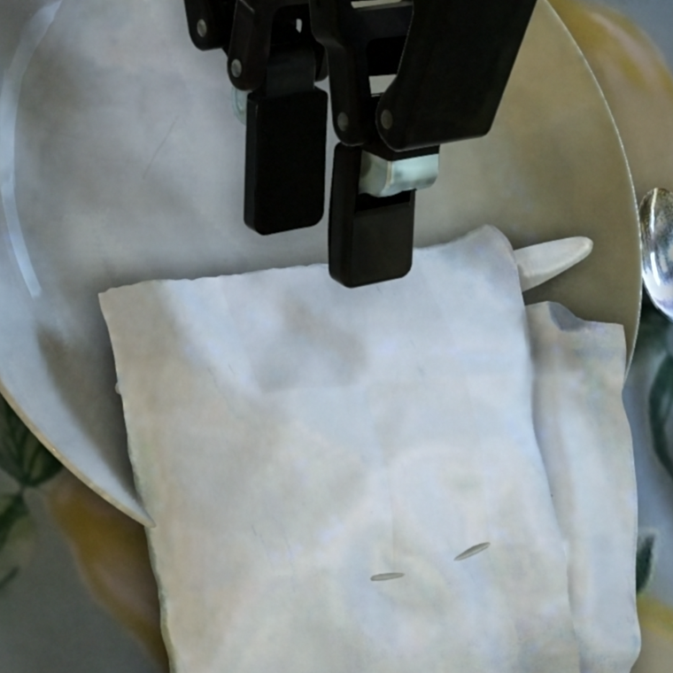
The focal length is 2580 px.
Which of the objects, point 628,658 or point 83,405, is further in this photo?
point 628,658

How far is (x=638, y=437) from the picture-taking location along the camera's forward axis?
0.761 metres

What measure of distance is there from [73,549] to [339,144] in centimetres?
12.7

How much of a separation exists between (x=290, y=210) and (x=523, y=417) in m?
0.087

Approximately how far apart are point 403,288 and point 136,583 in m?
0.109

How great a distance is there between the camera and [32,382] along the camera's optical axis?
2.134ft

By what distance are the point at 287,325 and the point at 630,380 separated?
133 mm

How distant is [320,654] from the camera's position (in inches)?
26.23

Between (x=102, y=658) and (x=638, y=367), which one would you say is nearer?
(x=102, y=658)

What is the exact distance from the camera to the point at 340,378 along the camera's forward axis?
67.7cm

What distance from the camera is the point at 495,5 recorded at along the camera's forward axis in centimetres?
59.4

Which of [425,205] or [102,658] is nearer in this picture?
[102,658]

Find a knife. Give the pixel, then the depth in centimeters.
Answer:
[561,255], 73.7 centimeters

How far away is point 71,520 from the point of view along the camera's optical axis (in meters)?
0.671

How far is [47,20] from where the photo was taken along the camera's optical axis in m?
0.697

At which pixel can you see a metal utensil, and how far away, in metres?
[666, 260], 0.784 metres

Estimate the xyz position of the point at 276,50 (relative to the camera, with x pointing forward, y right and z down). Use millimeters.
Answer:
(672, -16, -75)

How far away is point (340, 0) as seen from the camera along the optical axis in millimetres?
620

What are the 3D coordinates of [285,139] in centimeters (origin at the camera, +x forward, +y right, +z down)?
(67.9, -1.3, -5.2)
